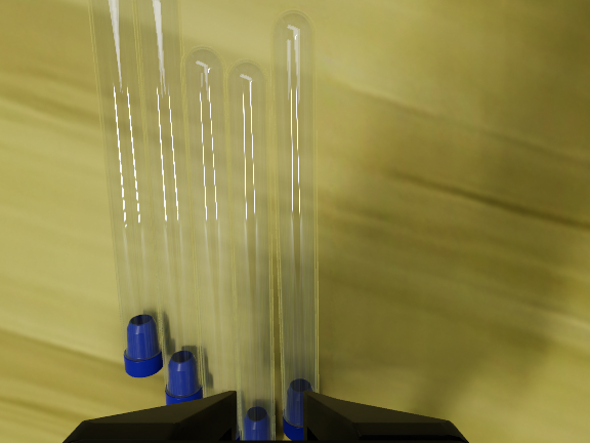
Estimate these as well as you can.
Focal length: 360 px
> What's the depth of the clear test tube at pixel 294,269 in this frame? A rough figure will do.
13 cm
> how long is the clear test tube at pixel 294,269
A rough figure will do.
15 cm
